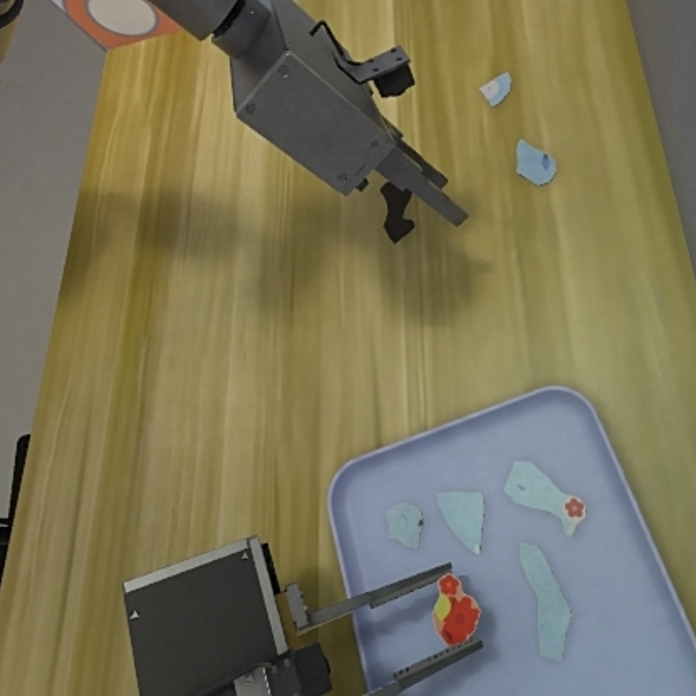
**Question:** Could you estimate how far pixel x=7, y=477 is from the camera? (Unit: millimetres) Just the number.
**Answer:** 1629

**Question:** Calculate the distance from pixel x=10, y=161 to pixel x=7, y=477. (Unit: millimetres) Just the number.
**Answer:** 956

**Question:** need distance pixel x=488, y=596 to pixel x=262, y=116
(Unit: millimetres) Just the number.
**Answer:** 345

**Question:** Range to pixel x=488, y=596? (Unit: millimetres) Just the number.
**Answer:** 453

